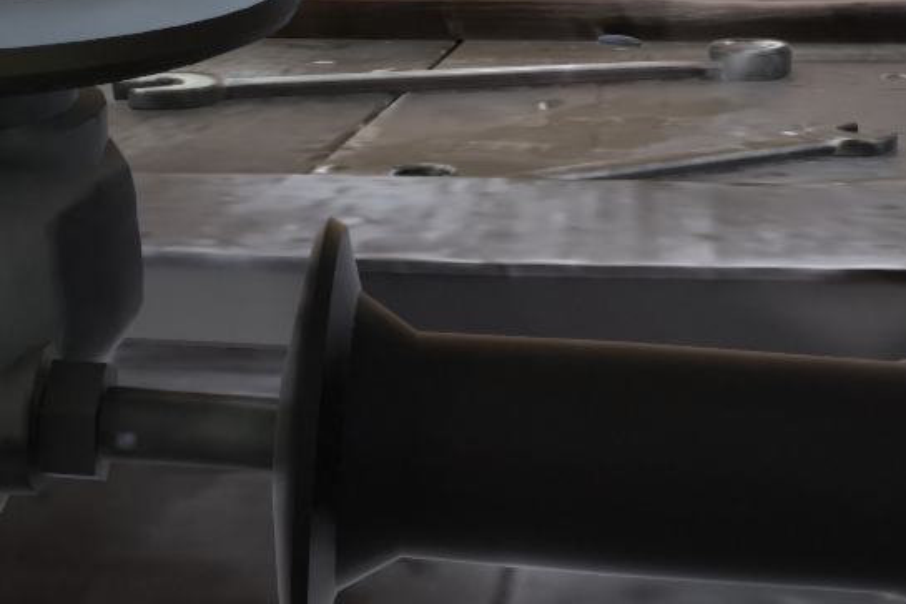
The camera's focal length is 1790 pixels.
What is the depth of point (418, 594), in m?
0.258
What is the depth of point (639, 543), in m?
0.227
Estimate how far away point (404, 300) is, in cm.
35.5
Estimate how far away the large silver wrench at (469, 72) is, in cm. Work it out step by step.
True span ≈ 24.5 cm
Edges: (111, 90), (791, 57)
Span in the image = √((791 − 111)² + (90 − 57)²) = 681 px
Distance from the camera = focal length × true span ÷ span in the image = 1790 × 24.5 ÷ 681 = 64.4 cm
